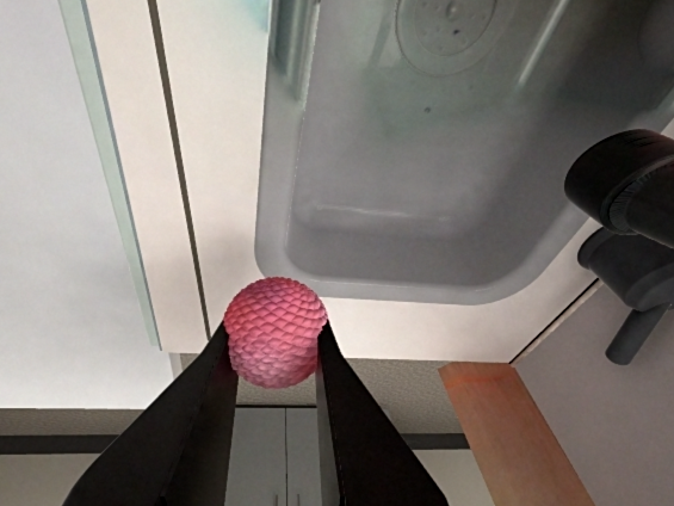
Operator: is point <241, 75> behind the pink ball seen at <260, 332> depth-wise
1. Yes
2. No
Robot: 1. Yes
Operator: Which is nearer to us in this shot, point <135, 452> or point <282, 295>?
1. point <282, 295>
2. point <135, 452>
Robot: 2. point <135, 452>
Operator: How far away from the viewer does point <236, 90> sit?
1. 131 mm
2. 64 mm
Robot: 1. 131 mm
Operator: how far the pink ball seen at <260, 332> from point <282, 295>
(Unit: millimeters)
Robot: 14 mm
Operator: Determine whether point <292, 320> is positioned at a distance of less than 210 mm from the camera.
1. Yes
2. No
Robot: 1. Yes
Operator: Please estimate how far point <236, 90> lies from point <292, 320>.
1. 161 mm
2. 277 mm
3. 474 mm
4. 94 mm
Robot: 4. 94 mm
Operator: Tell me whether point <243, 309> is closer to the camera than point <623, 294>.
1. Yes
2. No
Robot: 1. Yes
